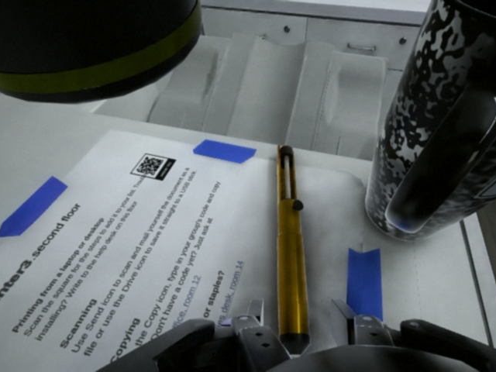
### State the gripper-frame displacement from the fingertips to the spot at pixel (127, 215). Tell me briefly.
Roughly 138 millimetres to the left, 64 millimetres up and 51 millimetres forward.

### The spot at pixel (309, 67): lateral and vertical shift needed to align the TCP? Tell me briefly.
44 millimetres to the right and 297 millimetres up.

### Should the TCP slide left or right to align with the spot at pixel (367, 302)? Tell me briefly.
Should be right.

### Measured only along the gripper's pointing direction, how far away from the fingertips is the spot at pixel (367, 302)? Tell me briefly.
About 18 millimetres, forward only.

### How much more must the gripper move forward for its fingers to be level with the spot at pixel (309, 67)? Tell me briefly.
About 200 millimetres, forward only.

